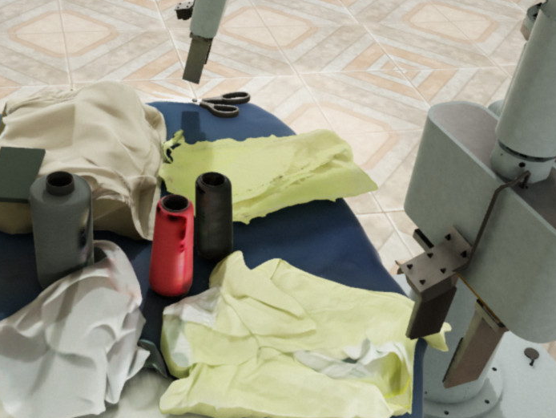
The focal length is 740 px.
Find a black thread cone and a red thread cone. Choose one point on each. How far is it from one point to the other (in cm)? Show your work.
Black thread cone: at (212, 188), depth ≈ 94.5 cm
Red thread cone: at (175, 261), depth ≈ 91.2 cm
Offset across the image ≈ 10.4 cm
Depth offset = 94.5 − 91.2 = 3.3 cm
Straight-line distance = √(offset across the image² + depth offset²) = √(10.4² + 3.3²) = 10.9 cm
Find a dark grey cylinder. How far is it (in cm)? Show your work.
Location: (55, 192)
Edge pixels: (33, 232), (92, 226)
Size in pixels = √((92 − 33)² + (232 − 226)²) = 59 px
Physical size ≈ 7.1 cm
Distance from the camera = focal length × physical size ÷ size in pixels = 740 × 7.1 ÷ 59 = 89.1 cm
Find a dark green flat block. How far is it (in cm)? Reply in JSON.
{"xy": [22, 163], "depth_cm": 99.1}
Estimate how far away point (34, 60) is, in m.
3.023
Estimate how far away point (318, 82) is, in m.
3.022
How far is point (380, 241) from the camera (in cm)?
226.4
